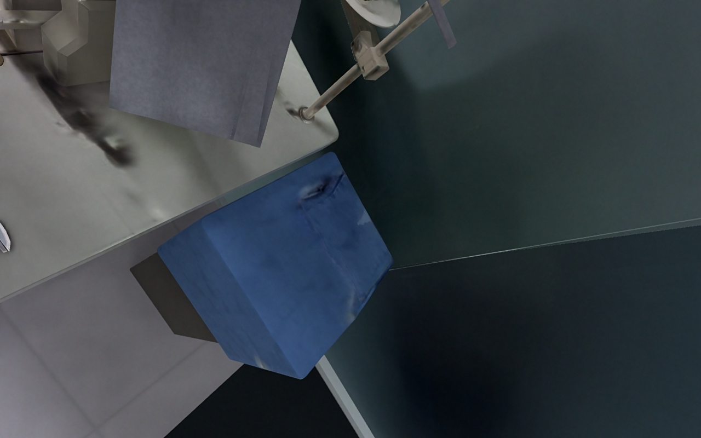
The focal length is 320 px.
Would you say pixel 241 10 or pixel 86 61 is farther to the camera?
pixel 86 61

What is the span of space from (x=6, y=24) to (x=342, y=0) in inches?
14.02

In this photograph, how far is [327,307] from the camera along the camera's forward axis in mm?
561

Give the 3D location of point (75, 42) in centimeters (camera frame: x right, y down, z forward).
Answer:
(-25.6, -16.4, 30.2)

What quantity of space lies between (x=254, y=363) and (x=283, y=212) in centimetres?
29.8

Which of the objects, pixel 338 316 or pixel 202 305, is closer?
pixel 338 316

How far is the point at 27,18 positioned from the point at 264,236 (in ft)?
1.118

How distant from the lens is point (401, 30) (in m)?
0.398

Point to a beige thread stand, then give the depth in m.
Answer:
(363, 19), 0.440 m

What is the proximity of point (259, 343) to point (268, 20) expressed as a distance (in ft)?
1.576

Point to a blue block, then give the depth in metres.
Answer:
[241, 277], 0.476 metres

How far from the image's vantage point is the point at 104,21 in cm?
28.9

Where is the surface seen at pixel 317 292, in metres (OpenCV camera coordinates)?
(-0.056, 0.126, 0.555)

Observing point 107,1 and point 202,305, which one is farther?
point 202,305

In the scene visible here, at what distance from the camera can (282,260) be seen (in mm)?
524

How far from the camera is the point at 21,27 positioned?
292 millimetres

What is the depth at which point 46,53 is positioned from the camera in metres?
0.324

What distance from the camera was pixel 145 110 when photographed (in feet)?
0.693

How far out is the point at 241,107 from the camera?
0.203m
